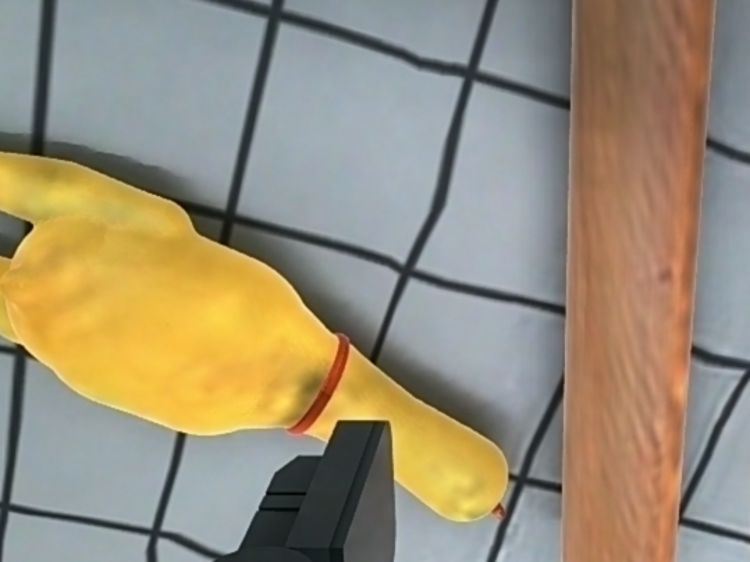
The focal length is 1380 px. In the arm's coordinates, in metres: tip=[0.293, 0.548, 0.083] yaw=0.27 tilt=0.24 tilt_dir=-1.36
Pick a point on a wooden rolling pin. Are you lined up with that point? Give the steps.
Wooden rolling pin: pixel (650, 237)
Spot straight below the gripper: (580, 202)
Error right in the picture ≈ 0.013 m
Error up in the picture ≈ -0.005 m
Picture right, in the arm's axes = (cos(yaw), sin(yaw)) = (cos(0.27), sin(0.27)) = (0.964, 0.267)
Picture up, in the arm's axes = (-sin(yaw), cos(yaw)) = (-0.267, 0.964)
Move = error right * picture right + error up * picture up = 0.013 * (0.964, 0.267) + (-0.005) * (-0.267, 0.964) = (0.014, -0.001) m
Target = tip + move = (0.293, 0.548) + (0.014, -0.001) = (0.307, 0.547) m
Distance to move = sqrt(0.014^2 + (-0.001)^2) = 0.014 m
Lined up (within 0.02 m)? 0.014 < 0.02, so yes
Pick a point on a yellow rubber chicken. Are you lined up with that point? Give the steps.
Yellow rubber chicken: pixel (81, 263)
Spot straight below the gripper: (580, 202)
Error right in the picture ≈ -0.094 m
Error up in the picture ≈ -0.012 m
Picture right, in the arm's axes = (cos(yaw), sin(yaw)) = (cos(0.27), sin(0.27)) = (0.964, 0.267)
Picture up, in the arm's axes = (-sin(yaw), cos(yaw)) = (-0.267, 0.964)
Move = error right * picture right + error up * picture up = -0.094 * (0.964, 0.267) + (-0.012) * (-0.267, 0.964) = (-0.087, -0.037) m
Target = tip + move = (0.293, 0.548) + (-0.087, -0.037) = (0.206, 0.511) m
Distance to move = sqrt((-0.087)^2 + (-0.037)^2) = 0.095 m
Lined up (within 0.02 m)? 0.095 >= 0.02, so no
